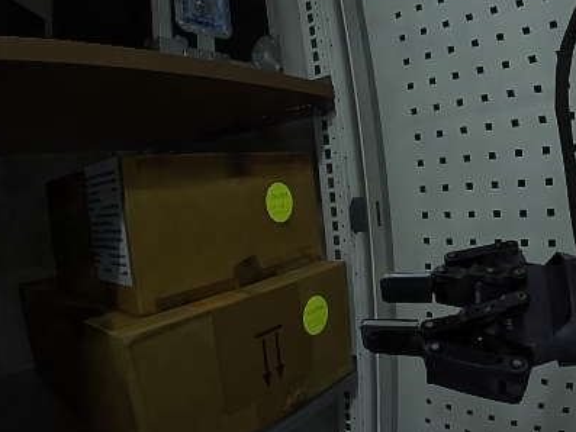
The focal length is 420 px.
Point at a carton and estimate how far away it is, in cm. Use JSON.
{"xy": [141, 241], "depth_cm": 47.5}
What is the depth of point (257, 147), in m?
0.869
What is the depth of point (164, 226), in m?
0.500
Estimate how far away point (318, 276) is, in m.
0.641
